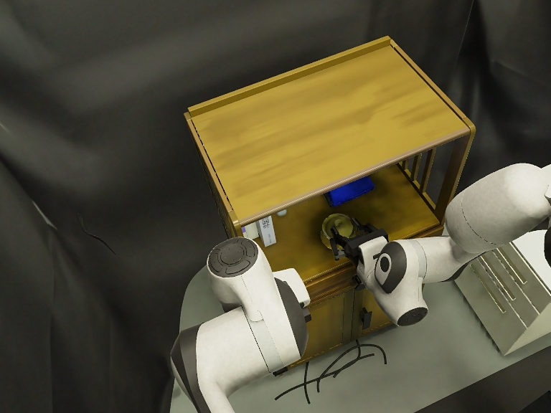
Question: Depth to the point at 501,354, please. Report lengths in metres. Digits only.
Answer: 1.80

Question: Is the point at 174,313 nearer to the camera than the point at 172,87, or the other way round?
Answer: point at 172,87

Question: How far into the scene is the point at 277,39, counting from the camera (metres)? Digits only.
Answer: 1.58

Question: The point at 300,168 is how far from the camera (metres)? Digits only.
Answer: 1.04

